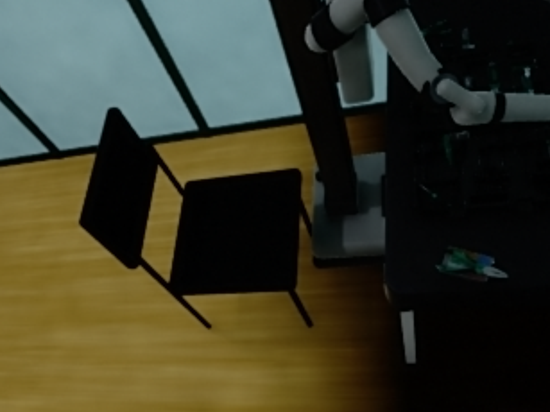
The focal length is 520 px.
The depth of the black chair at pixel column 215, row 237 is 1.93 meters.
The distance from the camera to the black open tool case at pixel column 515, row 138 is 1.51 meters.
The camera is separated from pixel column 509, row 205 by 1.39 meters.
